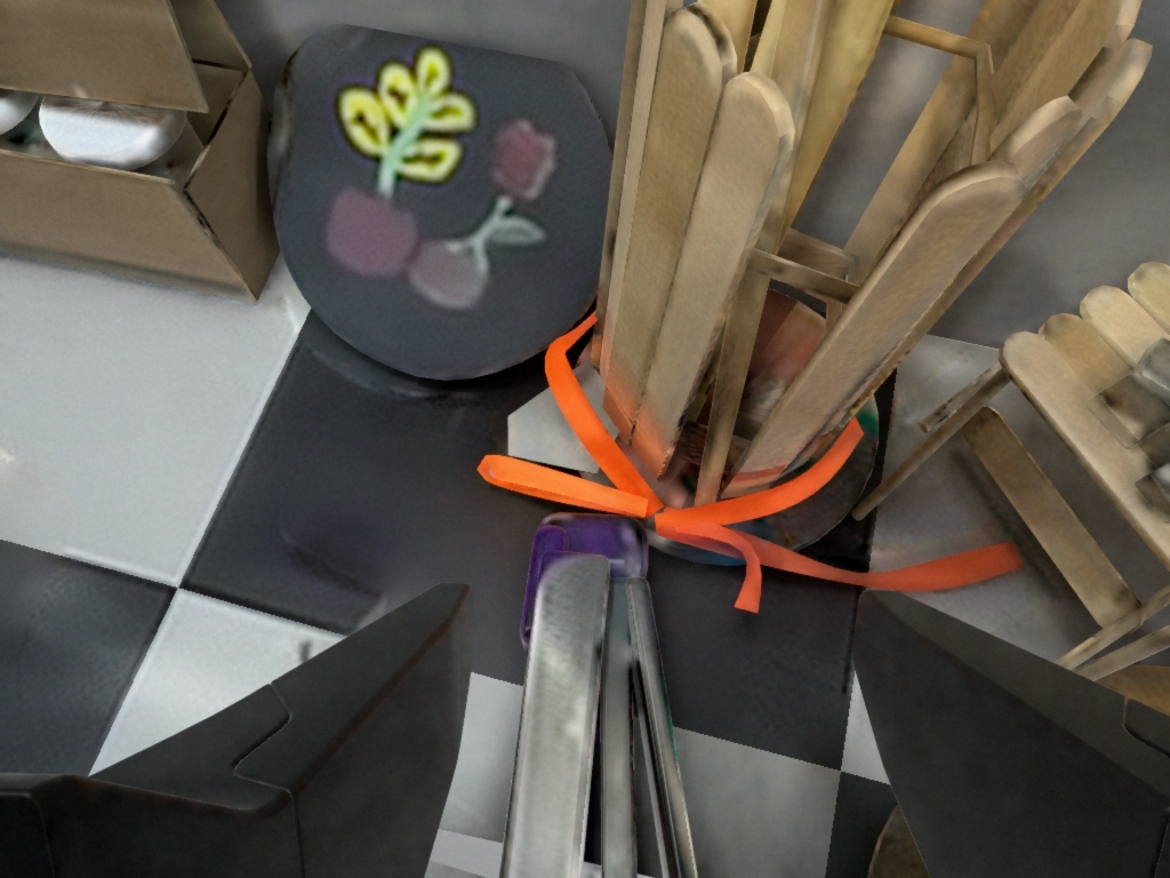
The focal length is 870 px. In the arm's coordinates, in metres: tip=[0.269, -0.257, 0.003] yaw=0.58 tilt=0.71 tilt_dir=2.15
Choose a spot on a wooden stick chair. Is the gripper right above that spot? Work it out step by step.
Wooden stick chair: at (1036, 368)
Where the gripper would land: (639, 687)
Error right in the picture ≈ 0.066 m
Error up in the picture ≈ 0.049 m
Picture right, in the arm's axes = (cos(yaw), sin(yaw)) = (cos(0.58), sin(0.58)) = (0.836, 0.548)
Picture up, in the arm's axes = (-sin(yaw), cos(yaw)) = (-0.548, 0.836)
Move = error right × picture right + error up × picture up = 0.066 × (0.836, 0.548) + 0.049 × (-0.548, 0.836) = (0.028, 0.077) m
New position = tip + move = (0.269, -0.257) + (0.028, 0.077) = (0.297, -0.180) m
Distance to move = √(0.028² + 0.077²) = 0.082 m
Lined up (within 0.02 m)? 0.082 ≥ 0.02, so no
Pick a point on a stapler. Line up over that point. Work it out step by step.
Stapler: at (562, 614)
Where the gripper would land: (639, 687)
Error right in the picture ≈ -0.015 m
Error up in the picture ≈ 0.012 m
Picture right, in the arm's axes = (cos(yaw), sin(yaw)) = (cos(0.58), sin(0.58)) = (0.836, 0.548)
Picture up, in the arm's axes = (-sin(yaw), cos(yaw)) = (-0.548, 0.836)
Move = error right × picture right + error up × picture up = -0.015 × (0.836, 0.548) + 0.012 × (-0.548, 0.836) = (-0.019, 0.002) m
New position = tip + move = (0.269, -0.257) + (-0.019, 0.002) = (0.250, -0.255) m
Distance to move = √((-0.019)² + 0.002²) = 0.019 m
Already lined up (within 0.02 m)? 0.019 < 0.02, so yes
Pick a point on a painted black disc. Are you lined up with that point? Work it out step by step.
Painted black disc: at (466, 145)
Where the gripper would land: (639, 687)
Error right in the picture ≈ -0.037 m
Error up in the picture ≈ 0.111 m
Picture right, in the arm's axes = (cos(yaw), sin(yaw)) = (cos(0.58), sin(0.58)) = (0.836, 0.548)
Picture up, in the arm's axes = (-sin(yaw), cos(yaw)) = (-0.548, 0.836)
Move = error right × picture right + error up × picture up = -0.037 × (0.836, 0.548) + 0.111 × (-0.548, 0.836) = (-0.092, 0.073) m
New position = tip + move = (0.269, -0.257) + (-0.092, 0.073) = (0.177, -0.184) m
Distance to move = √((-0.092)² + 0.073²) = 0.117 m
Lined up (within 0.02 m)? 0.117 ≥ 0.02, so no
